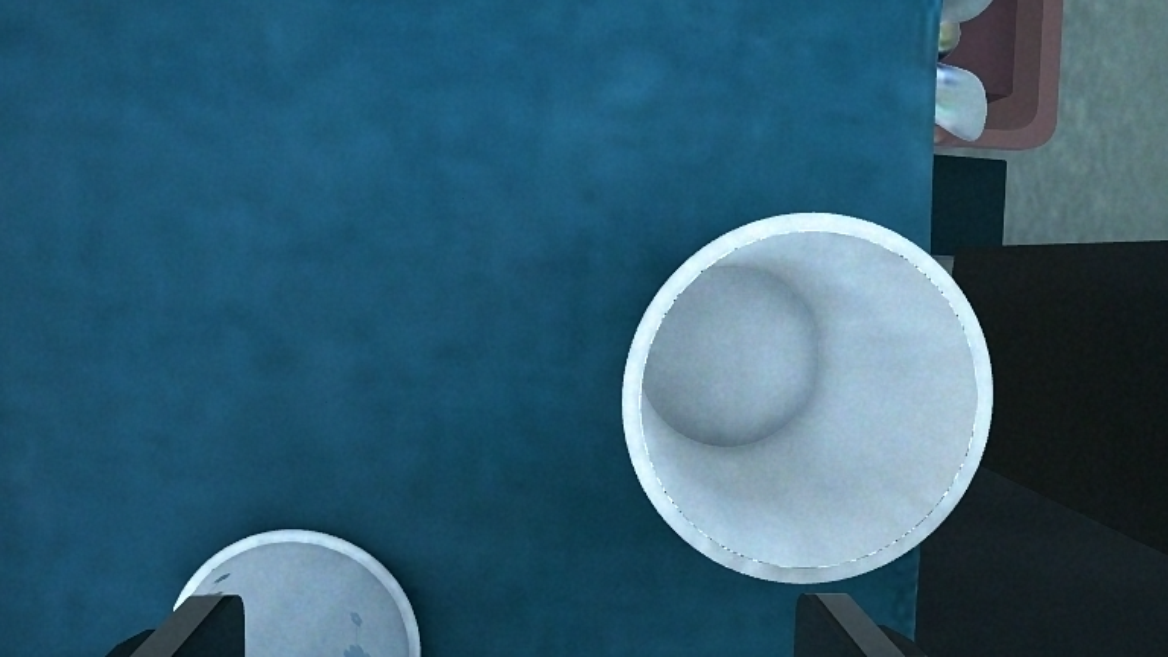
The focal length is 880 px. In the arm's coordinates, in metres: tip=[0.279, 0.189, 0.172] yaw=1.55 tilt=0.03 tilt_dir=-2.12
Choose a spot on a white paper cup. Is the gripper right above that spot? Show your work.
White paper cup: at (846, 388)
Spot straight below the gripper: (537, 467)
Gap right in the picture ≈ 0.081 m
Gap up in the picture ≈ 0.029 m
Picture right, in the arm's axes = (cos(yaw), sin(yaw)) = (cos(1.55), sin(1.55)) = (0.021, 1.000)
Picture up, in the arm's axes = (-sin(yaw), cos(yaw)) = (-1.000, 0.021)
Move = gap right × picture right + gap up × picture up = 0.081 × (0.021, 1.000) + 0.029 × (-1.000, 0.021) = (-0.027, 0.082) m
New position = tip + move = (0.279, 0.189) + (-0.027, 0.082) = (0.252, 0.271) m
Distance to move = √((-0.027)² + 0.082²) = 0.086 m
Lined up (within 0.02 m)? 0.086 ≥ 0.02, so no
